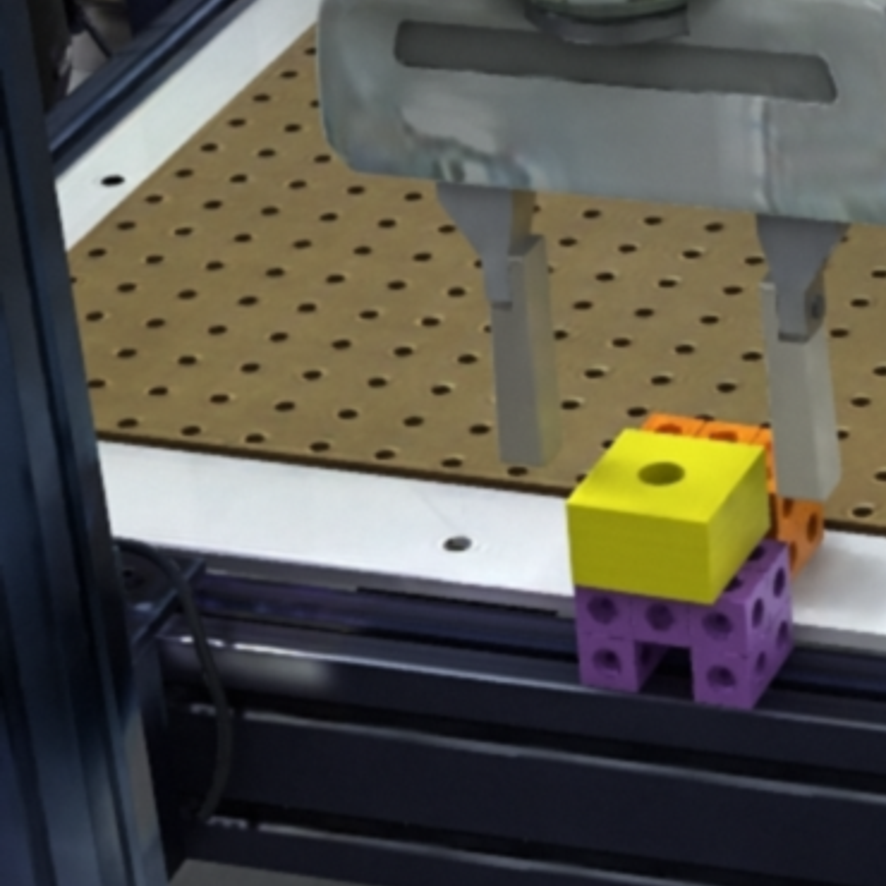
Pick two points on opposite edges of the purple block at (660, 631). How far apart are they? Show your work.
Real size ≈ 7.1 cm
Endpoints: (577, 638), (792, 620)
Size in pixels = √((792 - 577)² + (638 - 620)²) = 216 px
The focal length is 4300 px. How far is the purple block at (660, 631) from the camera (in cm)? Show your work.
Depth = focal length · real size / size in pixels = 4300 · 7.1 / 216 = 141.3 cm
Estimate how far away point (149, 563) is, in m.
1.47
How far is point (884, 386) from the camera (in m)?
1.55
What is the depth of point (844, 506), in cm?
147.1
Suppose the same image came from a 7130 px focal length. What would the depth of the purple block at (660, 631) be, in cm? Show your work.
Depth = focal length · real size / size in pixels = 7130 · 7.1 / 216 = 234.4 cm
